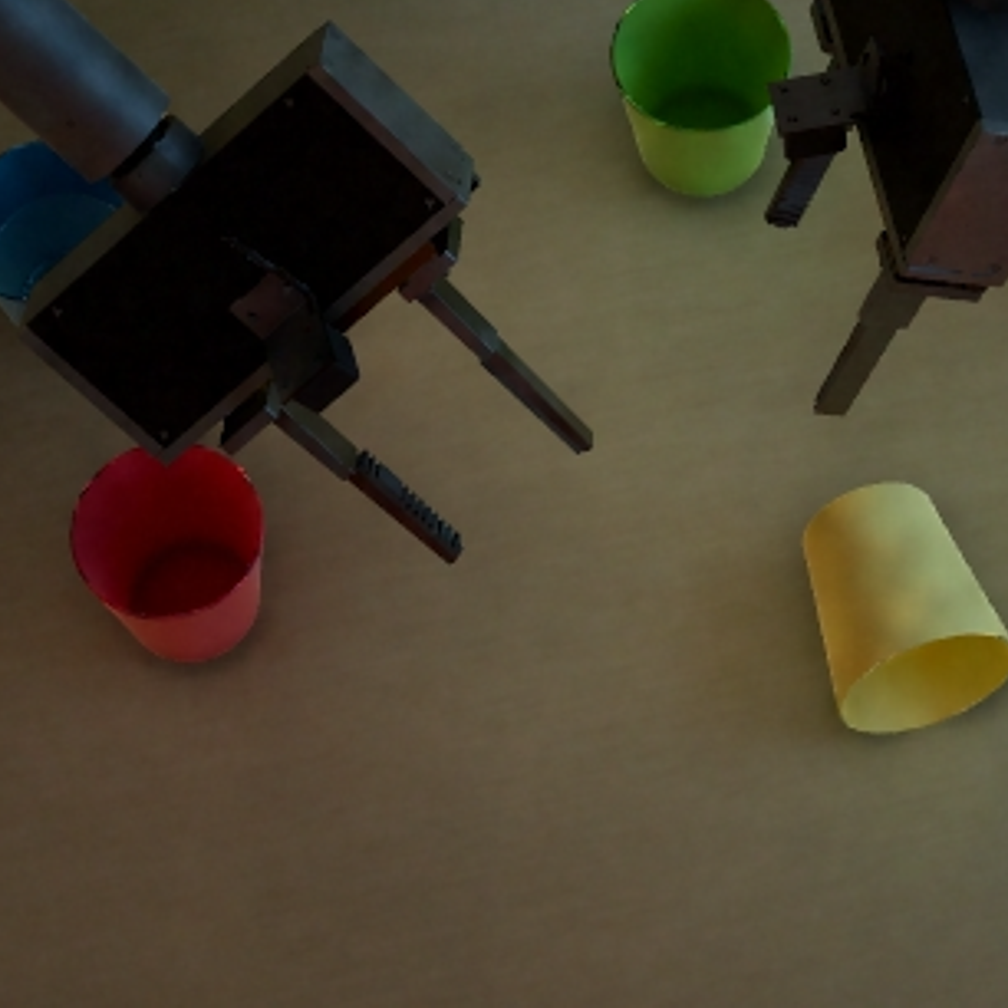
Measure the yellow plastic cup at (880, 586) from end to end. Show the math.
True size: about 10.3 cm
Opposite edges: (837, 499), (946, 717)
Size in pixels = sqrt((946 - 837)^2 + (717 - 499)^2) = 244 px
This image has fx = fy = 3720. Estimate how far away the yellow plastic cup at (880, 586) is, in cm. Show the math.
Depth = focal length * true size / size in pixels = 3720 * 10.3 / 244 = 157.0 cm
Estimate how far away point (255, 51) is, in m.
1.664
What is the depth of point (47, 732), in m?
1.533
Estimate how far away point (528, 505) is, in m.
1.576
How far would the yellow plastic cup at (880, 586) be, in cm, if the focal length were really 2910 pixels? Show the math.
Depth = focal length * true size / size in pixels = 2910 * 10.3 / 244 = 122.8 cm
